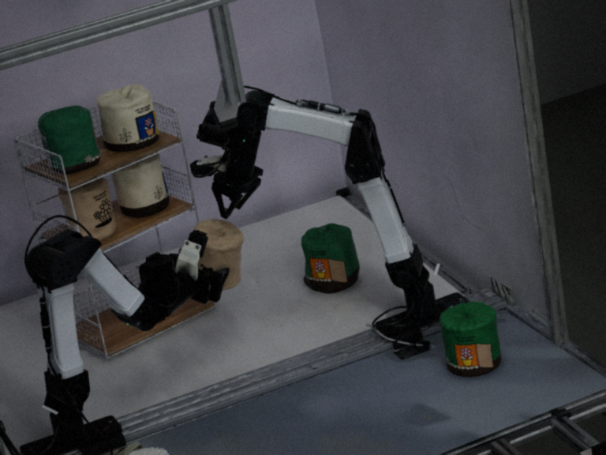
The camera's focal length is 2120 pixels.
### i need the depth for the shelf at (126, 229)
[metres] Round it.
The shelf at (126, 229) sits 4.6 meters from the camera.

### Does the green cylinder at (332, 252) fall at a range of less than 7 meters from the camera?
Yes

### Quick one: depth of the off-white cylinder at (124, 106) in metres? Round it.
The off-white cylinder at (124, 106) has a depth from the camera of 4.6 meters.

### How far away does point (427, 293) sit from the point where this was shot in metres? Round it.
The scene depth at point (427, 293) is 4.5 meters.

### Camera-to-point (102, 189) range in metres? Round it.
From the viewpoint of this photo, point (102, 189) is 4.6 meters away.

